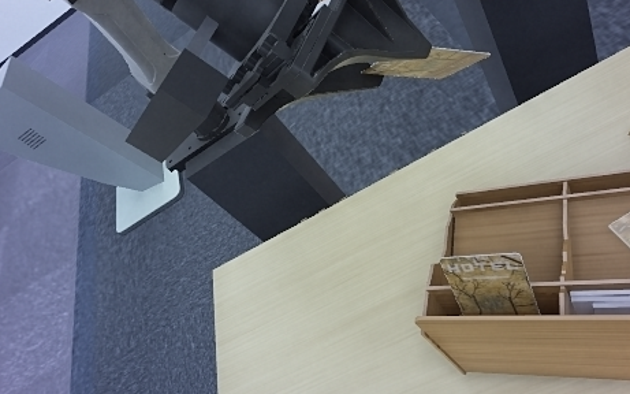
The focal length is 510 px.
Camera distance of the surface at x=79, y=167?
=> 207.6 cm
Camera distance of the card @ x=440, y=63?
=> 38.7 cm
Camera distance of the surface at x=608, y=209?
=> 39.2 cm
Camera distance of the surface at x=372, y=307?
=> 51.9 cm
Camera distance of the surface at x=161, y=134?
=> 27.7 cm
Camera distance of the surface at x=402, y=119?
=> 171.7 cm
How much distance lies between the card @ x=440, y=63 and the surface at x=372, y=307, point to point?
=> 25.3 cm
From the camera's point of view, is the surface at x=246, y=110 or the surface at x=144, y=26 farther away?
=> The surface at x=144, y=26
